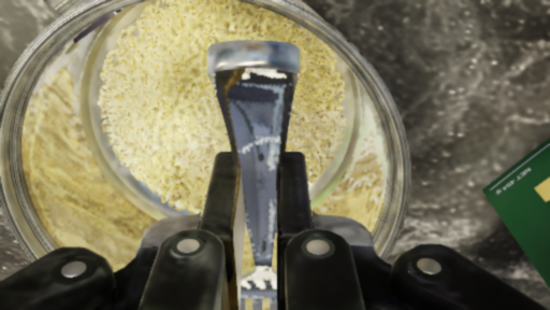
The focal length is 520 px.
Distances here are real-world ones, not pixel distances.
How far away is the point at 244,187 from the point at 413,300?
5.8cm

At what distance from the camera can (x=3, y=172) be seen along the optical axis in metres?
0.220

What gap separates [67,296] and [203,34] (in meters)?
0.216

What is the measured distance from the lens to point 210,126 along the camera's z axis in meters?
0.304

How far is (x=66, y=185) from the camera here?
0.881 ft

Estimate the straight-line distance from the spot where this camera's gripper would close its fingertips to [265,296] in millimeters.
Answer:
88

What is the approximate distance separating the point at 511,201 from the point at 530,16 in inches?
4.16

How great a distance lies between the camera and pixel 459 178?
332 mm

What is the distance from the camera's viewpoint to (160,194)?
325 mm

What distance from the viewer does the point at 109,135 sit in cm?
30.8

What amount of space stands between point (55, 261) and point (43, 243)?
6.68 inches

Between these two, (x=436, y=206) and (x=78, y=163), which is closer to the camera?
(x=78, y=163)

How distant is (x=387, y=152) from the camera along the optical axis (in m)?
0.224

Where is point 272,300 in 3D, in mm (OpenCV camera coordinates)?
(-1, 60, 214)

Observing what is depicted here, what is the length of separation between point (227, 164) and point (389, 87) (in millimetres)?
200

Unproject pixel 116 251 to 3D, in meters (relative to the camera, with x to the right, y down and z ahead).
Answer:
(-0.085, 0.052, 0.281)

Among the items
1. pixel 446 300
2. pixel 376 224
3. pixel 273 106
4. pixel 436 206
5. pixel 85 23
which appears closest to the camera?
pixel 446 300

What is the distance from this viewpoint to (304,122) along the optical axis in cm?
30.3

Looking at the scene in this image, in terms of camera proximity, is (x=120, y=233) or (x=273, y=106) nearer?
(x=273, y=106)

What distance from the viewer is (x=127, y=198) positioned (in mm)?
315

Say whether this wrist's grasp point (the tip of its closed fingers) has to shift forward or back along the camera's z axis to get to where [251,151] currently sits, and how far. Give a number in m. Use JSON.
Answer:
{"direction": "back", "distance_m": 0.019}

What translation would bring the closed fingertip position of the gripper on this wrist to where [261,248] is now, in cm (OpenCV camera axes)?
(0.0, 2.0, 1.7)

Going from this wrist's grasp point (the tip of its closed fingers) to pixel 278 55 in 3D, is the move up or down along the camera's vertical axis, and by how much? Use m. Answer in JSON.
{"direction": "up", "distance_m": 0.024}

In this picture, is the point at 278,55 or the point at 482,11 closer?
the point at 278,55

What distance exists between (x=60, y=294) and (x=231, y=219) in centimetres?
3.5

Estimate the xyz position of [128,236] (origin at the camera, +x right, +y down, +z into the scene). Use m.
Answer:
(-0.083, 0.046, 0.296)

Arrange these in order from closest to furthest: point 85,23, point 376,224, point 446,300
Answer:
point 446,300, point 85,23, point 376,224
